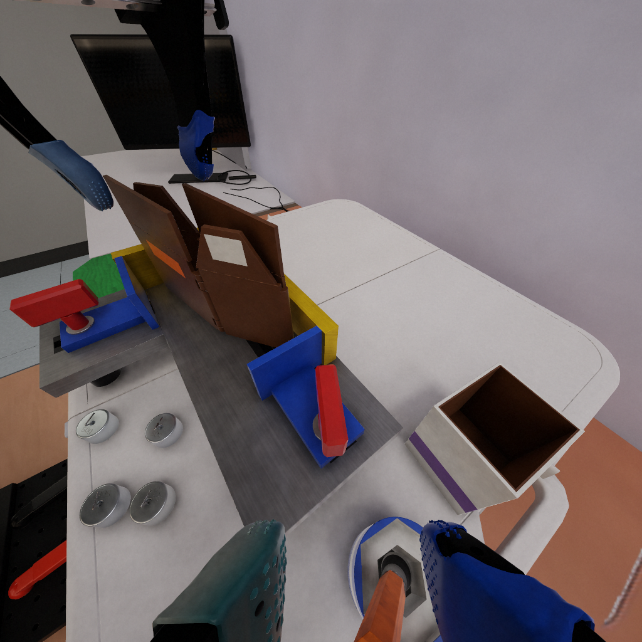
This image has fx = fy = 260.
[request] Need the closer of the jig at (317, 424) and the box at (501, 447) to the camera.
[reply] jig
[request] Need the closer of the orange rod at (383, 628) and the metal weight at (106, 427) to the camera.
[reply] orange rod
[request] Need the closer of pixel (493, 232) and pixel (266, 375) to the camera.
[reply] pixel (266, 375)
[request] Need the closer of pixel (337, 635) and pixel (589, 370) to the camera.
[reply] pixel (337, 635)
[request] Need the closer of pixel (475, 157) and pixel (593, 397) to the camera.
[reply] pixel (593, 397)
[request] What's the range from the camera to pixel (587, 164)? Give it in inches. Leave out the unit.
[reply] 13.4
